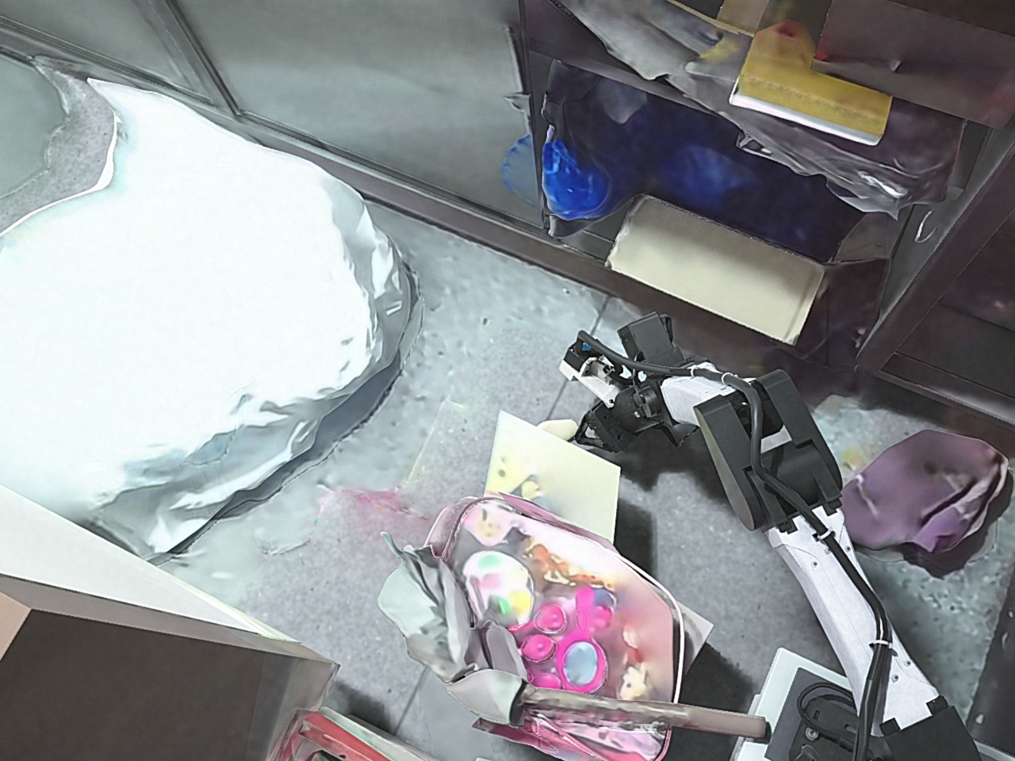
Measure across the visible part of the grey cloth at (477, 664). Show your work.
Actual size ≈ 21.2 cm
Endpoints: (393, 572), (523, 714)
Apparent size = √((523 - 393)² + (714 - 572)²) = 193 px
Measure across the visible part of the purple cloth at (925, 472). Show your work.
Actual size ≈ 15.9 cm
Endpoints: (910, 542), (935, 429)
Apparent size = √((935 - 910)² + (542 - 429)²) = 116 px
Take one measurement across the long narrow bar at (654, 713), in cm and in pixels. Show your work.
Actual size ≈ 24.2 cm
Endpoints: (527, 698), (765, 727)
Apparent size = √((765 - 527)² + (727 - 698)²) = 240 px
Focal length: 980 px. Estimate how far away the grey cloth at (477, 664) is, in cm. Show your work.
Distance from the camera = focal length × actual size / apparent size = 980 × 21.2 / 193 = 107.6 cm
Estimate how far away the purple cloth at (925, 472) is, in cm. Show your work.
Distance from the camera = focal length × actual size / apparent size = 980 × 15.9 / 116 = 134.3 cm
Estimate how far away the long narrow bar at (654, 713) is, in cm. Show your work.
Distance from the camera = focal length × actual size / apparent size = 980 × 24.2 / 240 = 98.8 cm
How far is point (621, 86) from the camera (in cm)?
121.4
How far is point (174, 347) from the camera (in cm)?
128.0
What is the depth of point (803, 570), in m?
0.867
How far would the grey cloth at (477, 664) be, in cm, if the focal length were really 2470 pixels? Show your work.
Distance from the camera = focal length × actual size / apparent size = 2470 × 21.2 / 193 = 271.3 cm
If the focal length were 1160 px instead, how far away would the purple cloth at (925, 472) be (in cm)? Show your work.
Distance from the camera = focal length × actual size / apparent size = 1160 × 15.9 / 116 = 159.0 cm
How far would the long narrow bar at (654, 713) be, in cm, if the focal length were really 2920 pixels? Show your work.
Distance from the camera = focal length × actual size / apparent size = 2920 × 24.2 / 240 = 294.4 cm
